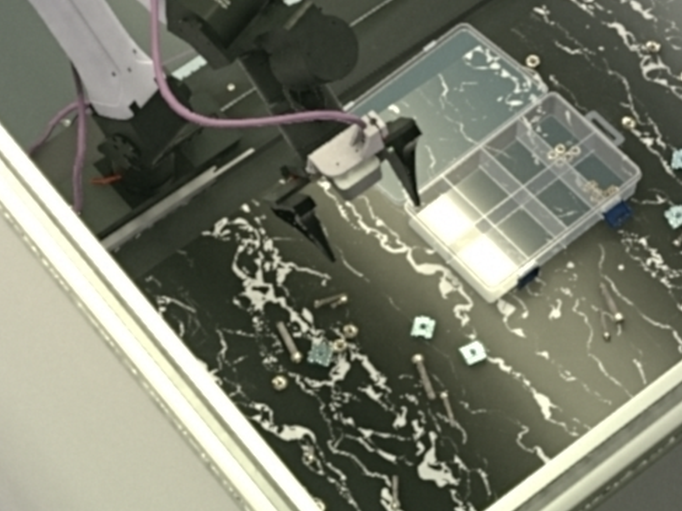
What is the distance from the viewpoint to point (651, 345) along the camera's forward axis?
2585 millimetres

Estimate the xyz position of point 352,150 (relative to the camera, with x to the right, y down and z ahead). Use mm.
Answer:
(9, -89, 2246)

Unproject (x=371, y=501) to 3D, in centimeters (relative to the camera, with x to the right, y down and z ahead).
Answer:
(2.9, 23.3, 250.8)

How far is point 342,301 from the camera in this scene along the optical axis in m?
2.610

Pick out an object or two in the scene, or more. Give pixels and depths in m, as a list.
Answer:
- clear compartment box (489,167): 2.668 m

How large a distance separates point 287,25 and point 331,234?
1.511ft

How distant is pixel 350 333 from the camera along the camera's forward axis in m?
2.590

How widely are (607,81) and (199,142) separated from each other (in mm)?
425

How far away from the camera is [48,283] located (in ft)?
5.407

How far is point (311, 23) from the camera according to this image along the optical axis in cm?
223.6

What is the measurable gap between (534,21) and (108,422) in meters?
1.148

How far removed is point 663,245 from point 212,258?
0.448 m

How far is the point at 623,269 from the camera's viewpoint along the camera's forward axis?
2.627m

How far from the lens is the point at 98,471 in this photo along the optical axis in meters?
1.877

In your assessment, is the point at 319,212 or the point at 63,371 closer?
the point at 63,371

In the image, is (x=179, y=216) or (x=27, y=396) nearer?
(x=27, y=396)

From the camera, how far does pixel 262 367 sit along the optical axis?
2.580 m
